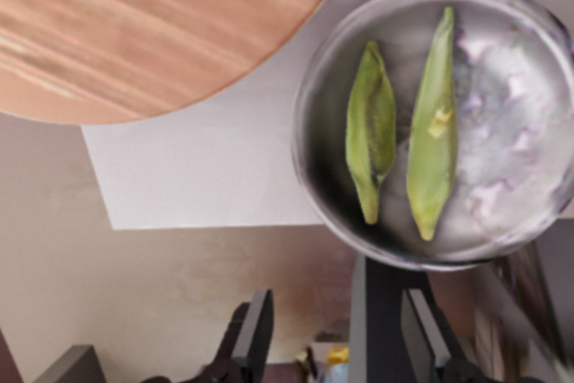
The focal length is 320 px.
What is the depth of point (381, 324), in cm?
53.1
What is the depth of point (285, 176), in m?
0.379
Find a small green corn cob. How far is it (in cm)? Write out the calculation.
Pixel: (372, 154)
Endpoints: (370, 41), (370, 223)
Apparent size = 223 − 41 = 182 px
True size ≈ 18.4 cm
Depth = focal length × true size ÷ apparent size = 320 × 18.4 ÷ 182 = 32.4 cm
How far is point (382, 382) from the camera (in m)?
0.430
